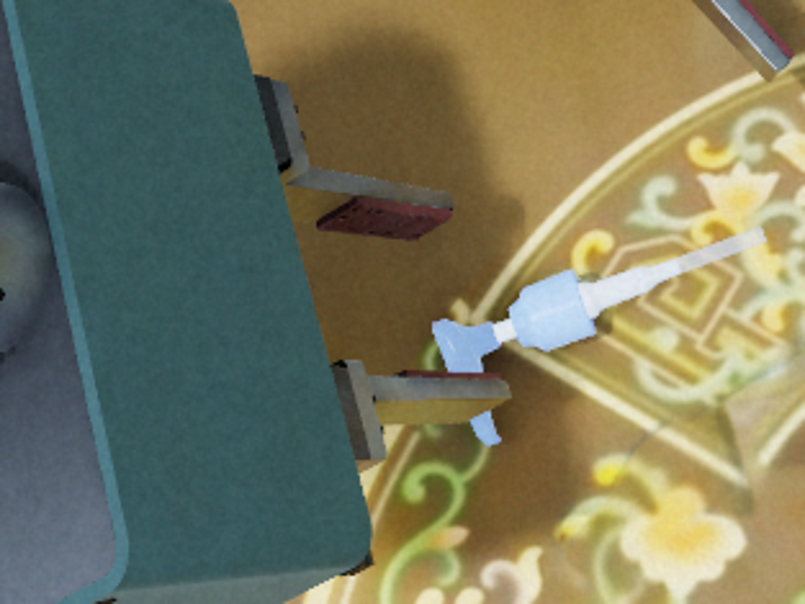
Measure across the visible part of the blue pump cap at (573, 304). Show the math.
Real size ~ 10.1 cm
Endpoints: (442, 356), (761, 231)
Size in pixels = sqrt((761 - 442)**2 + (356 - 231)**2) = 343 px
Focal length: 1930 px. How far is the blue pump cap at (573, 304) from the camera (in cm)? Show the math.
Distance = focal length * real size / size in pixels = 1930 * 10.1 / 343 = 56.8 cm
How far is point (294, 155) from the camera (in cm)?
48.9
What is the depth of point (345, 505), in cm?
43.8
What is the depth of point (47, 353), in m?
0.406
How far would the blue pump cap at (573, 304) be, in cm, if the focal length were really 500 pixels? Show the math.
Distance = focal length * real size / size in pixels = 500 * 10.1 / 343 = 14.7 cm
